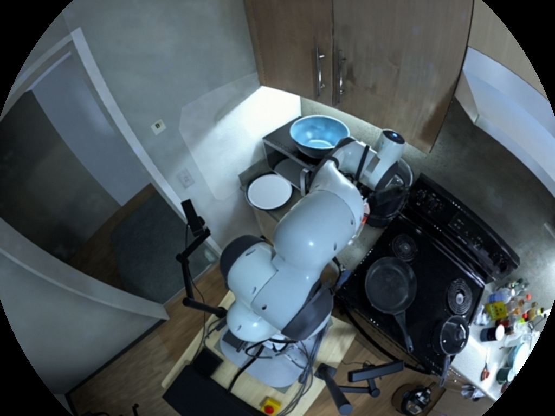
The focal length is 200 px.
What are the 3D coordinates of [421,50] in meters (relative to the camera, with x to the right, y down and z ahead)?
(0.380, -0.416, 0.314)

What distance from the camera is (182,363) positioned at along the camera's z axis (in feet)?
2.490

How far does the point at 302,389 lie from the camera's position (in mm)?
641

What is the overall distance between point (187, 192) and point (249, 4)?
1008 millimetres

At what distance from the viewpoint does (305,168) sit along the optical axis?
99.0 centimetres

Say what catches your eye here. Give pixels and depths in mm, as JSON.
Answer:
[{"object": "black frying pan", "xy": [384, 289], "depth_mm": 782}, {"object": "wooden cabinet door", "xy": [300, 54], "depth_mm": 621}]

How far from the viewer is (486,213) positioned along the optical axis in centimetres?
60.6

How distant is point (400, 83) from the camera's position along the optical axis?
438mm

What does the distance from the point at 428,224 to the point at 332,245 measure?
0.932 m

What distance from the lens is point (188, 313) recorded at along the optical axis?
1649 mm

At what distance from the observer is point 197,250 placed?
203.1 centimetres

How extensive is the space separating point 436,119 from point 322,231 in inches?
20.60

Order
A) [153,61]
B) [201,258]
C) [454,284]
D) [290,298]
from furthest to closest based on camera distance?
[201,258], [454,284], [153,61], [290,298]

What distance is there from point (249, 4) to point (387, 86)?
695 mm

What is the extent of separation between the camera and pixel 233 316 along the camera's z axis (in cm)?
32.7

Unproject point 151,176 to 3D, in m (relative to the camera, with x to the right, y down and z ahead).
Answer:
(-0.598, -0.148, 0.819)

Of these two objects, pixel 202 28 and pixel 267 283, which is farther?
pixel 202 28

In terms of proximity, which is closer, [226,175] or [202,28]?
[202,28]
